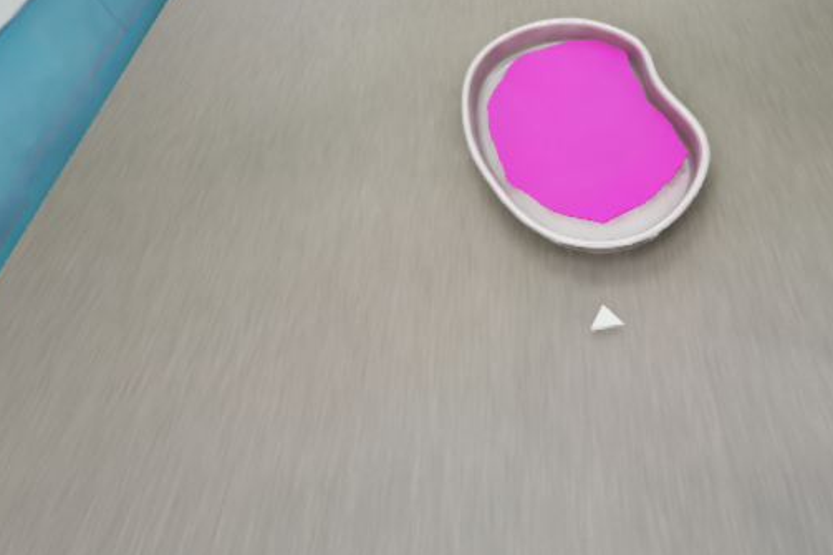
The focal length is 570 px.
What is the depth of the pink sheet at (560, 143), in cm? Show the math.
True span ≈ 10.5 cm
Edges: (506, 179), (642, 91)
Span in the image = √((642 - 506)² + (179 - 91)²) = 162 px
Depth = focal length · true span / span in the image = 570 · 10.5 / 162 = 36.9 cm
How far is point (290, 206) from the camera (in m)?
0.376
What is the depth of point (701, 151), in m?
0.310
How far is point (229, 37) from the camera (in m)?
0.525
